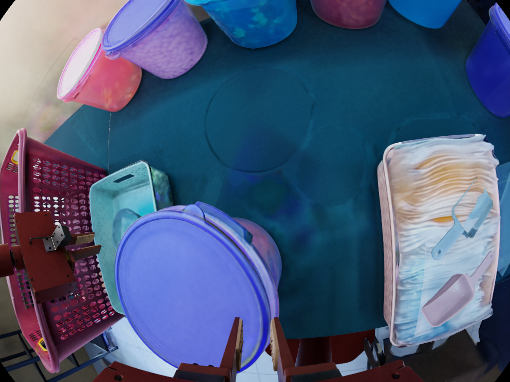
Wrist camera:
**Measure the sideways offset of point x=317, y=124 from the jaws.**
right 10.9 cm

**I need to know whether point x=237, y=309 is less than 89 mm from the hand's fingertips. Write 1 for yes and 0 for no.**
1

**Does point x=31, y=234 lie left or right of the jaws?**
left

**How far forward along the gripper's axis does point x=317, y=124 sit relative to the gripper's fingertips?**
19.4 cm

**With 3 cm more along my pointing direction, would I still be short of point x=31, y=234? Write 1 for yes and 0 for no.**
1

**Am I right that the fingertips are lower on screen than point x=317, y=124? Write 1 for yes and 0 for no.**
1

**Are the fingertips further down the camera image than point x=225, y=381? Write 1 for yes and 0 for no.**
0

